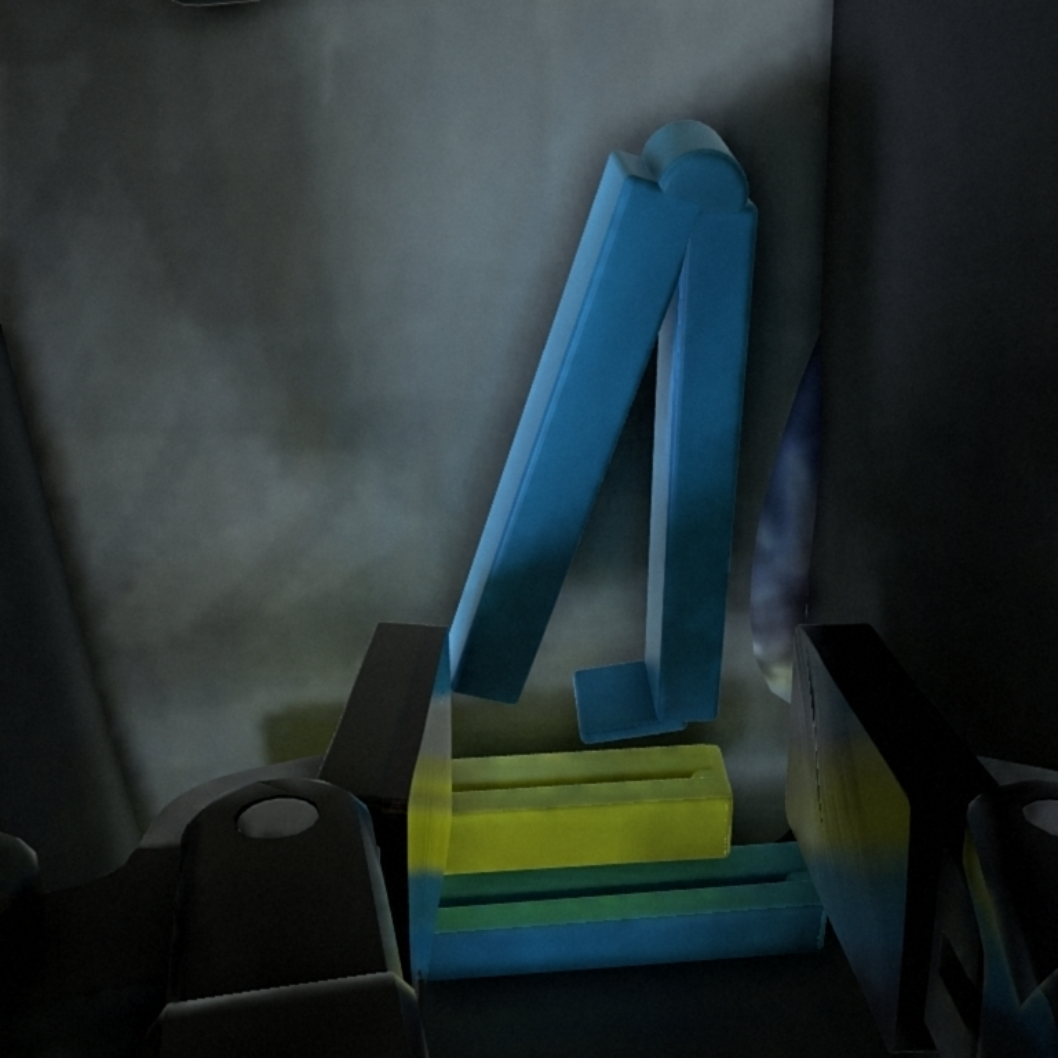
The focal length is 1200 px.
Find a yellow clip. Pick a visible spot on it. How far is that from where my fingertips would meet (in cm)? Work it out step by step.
Where the fingertips would meet: at (619, 711), depth ≈ 12.2 cm
Yellow clip: at (602, 830), depth ≈ 13.6 cm
Ahead = object depth - fingertip depth = 13.6 - 12.2 = 1.4 cm
Right of the fingertips ≈ -0.1 cm
Down from the fingertips ≈ 1.5 cm
Total distance = √(ahead² + right² + down²) = √(1.4² + (-0.1)² + 1.5²) = 2.1 cm
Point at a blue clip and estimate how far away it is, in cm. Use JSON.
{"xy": [674, 250], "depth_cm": 10.2}
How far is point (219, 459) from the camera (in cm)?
13.1
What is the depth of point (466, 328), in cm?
12.4
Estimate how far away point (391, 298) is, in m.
0.122
